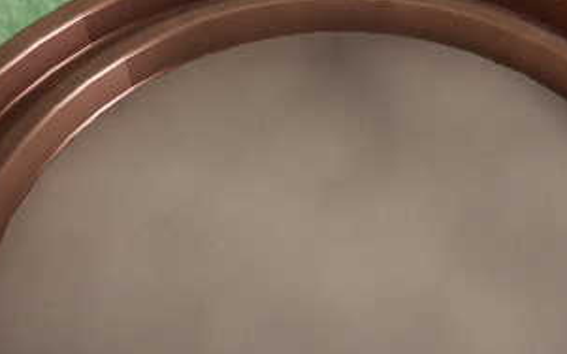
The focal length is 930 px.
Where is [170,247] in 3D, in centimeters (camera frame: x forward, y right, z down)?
(7.4, -0.9, 0.5)

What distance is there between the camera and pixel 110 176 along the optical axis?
7.9 centimetres

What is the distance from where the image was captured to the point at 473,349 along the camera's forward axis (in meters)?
0.07

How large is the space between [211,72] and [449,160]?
0.076 feet

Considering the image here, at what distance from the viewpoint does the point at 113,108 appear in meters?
0.08

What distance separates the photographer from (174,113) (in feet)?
0.27

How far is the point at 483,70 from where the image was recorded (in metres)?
0.08

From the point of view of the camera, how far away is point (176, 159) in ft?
0.26

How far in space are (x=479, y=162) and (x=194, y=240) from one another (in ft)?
0.08

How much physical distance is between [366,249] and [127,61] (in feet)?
0.09

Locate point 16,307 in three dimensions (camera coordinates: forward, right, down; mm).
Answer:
(72, -20, 10)

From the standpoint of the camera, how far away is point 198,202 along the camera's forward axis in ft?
0.25

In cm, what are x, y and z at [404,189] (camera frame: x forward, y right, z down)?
(7.6, 1.0, 0.1)

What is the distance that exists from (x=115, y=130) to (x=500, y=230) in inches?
1.32

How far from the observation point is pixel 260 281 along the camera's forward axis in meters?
0.07

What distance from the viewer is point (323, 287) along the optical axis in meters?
0.07
